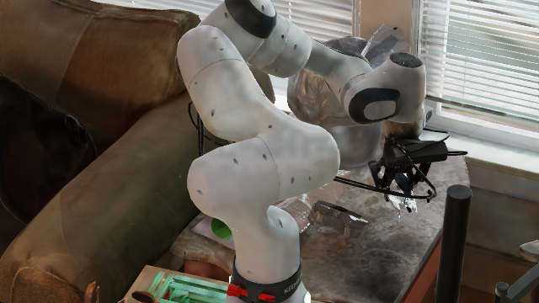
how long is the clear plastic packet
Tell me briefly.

0.13m end to end.

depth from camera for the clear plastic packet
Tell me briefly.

Looks like 2.41m.

